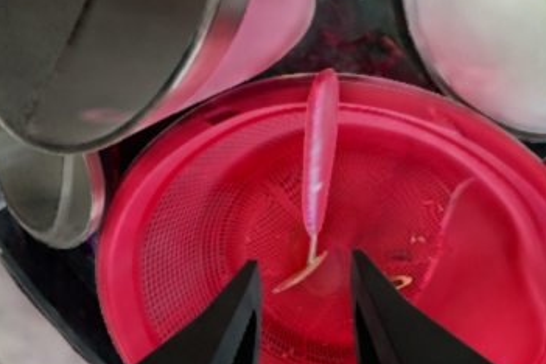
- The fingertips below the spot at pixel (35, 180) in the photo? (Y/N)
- Y.
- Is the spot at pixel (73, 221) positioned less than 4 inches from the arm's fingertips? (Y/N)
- N
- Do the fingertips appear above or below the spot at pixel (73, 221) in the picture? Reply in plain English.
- In the picture, the fingertips are below the spot at pixel (73, 221).
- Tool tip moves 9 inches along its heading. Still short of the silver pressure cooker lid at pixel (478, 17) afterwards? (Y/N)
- N
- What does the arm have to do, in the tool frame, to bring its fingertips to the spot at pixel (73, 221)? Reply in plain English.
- Measured from the fingertips in the tool frame, the spot at pixel (73, 221) lies 5.1 inches left, 1.3 inches down and 2.5 inches forward.
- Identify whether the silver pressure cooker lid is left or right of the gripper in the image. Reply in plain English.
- In this image, the silver pressure cooker lid sits on the gripper's right.
